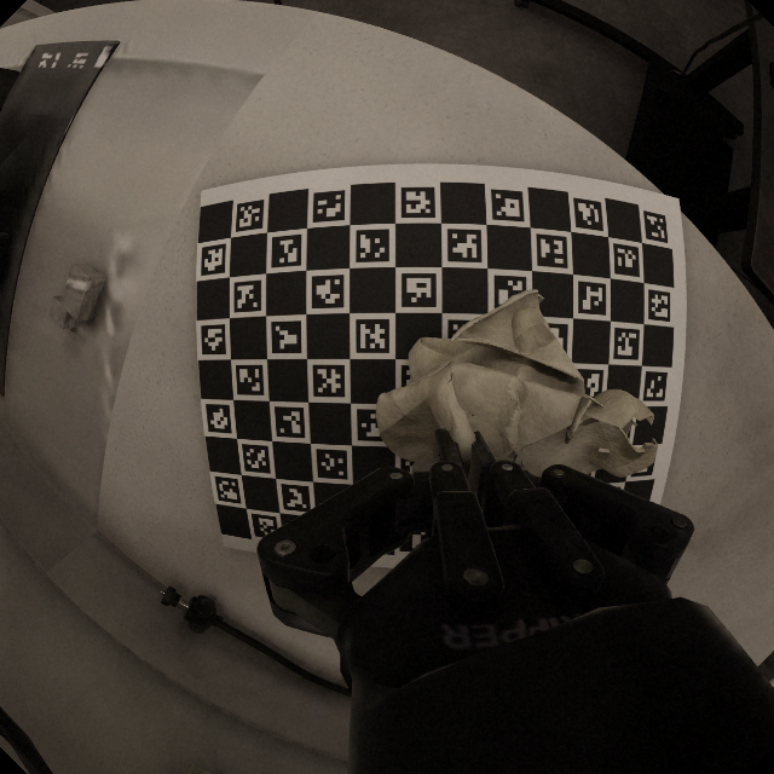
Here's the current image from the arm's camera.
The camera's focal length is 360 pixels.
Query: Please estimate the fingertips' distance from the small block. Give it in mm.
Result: 333 millimetres
